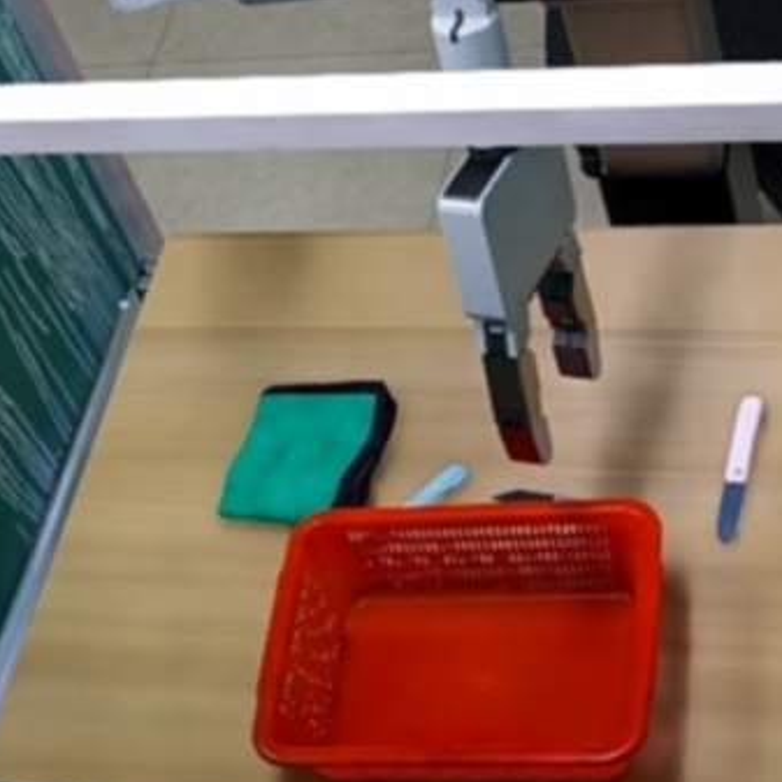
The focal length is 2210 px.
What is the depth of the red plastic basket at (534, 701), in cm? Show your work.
Actual size ≈ 35.8 cm
Edges: (266, 639), (659, 639)
Apparent size = 659 - 266 = 393 px
Distance = focal length · actual size / apparent size = 2210 · 35.8 / 393 = 201.3 cm
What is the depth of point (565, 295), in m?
1.911
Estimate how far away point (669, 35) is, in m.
2.182
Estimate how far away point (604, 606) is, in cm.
205.4
